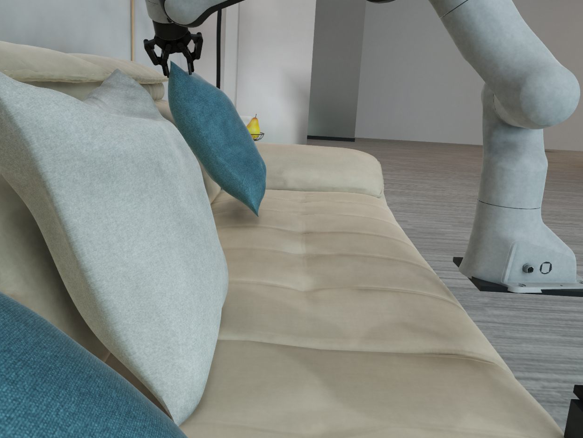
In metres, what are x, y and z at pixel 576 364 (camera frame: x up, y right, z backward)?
(-0.432, 0.847, -1.651)

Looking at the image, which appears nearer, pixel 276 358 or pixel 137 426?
pixel 137 426

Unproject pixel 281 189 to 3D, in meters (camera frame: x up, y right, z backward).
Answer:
(0.105, -0.034, -1.979)

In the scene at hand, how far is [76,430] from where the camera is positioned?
23.5cm

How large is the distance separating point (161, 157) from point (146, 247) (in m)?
0.10

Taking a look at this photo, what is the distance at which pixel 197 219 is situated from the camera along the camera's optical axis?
2.159 feet

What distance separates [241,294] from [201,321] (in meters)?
0.34

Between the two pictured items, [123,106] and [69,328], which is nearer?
[69,328]

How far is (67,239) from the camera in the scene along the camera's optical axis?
53.3 cm

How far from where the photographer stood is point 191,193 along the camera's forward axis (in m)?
0.66

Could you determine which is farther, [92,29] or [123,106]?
[92,29]

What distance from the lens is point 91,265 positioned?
0.54m

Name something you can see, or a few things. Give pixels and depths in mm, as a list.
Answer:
- blue cushion (237, 174): 1382 mm
- light grey cushion (114, 253): 557 mm

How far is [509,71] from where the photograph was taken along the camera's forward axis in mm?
893

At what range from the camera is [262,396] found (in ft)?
2.14

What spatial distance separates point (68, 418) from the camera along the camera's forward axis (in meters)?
0.24

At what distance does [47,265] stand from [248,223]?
0.78 metres

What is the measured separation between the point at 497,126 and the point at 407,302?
35.8 cm
